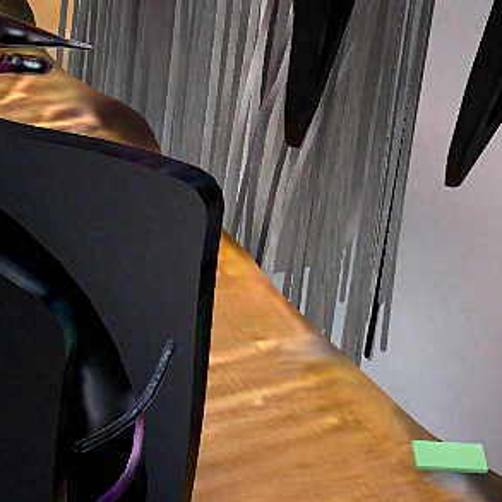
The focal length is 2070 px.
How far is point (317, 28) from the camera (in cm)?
47.3
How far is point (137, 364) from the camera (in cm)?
33.6
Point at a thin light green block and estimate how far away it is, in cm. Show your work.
Position in the image: (444, 461)
Edges: (413, 454), (484, 458)
Span in the image = sqrt((484 - 413)**2 + (458 - 454)**2) = 71 px
Real span ~ 1.7 cm
Depth = focal length * real span / span in the image = 2070 * 1.7 / 71 = 49.6 cm
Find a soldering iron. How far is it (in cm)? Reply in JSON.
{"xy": [12, 31], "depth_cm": 43.8}
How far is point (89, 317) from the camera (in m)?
0.334
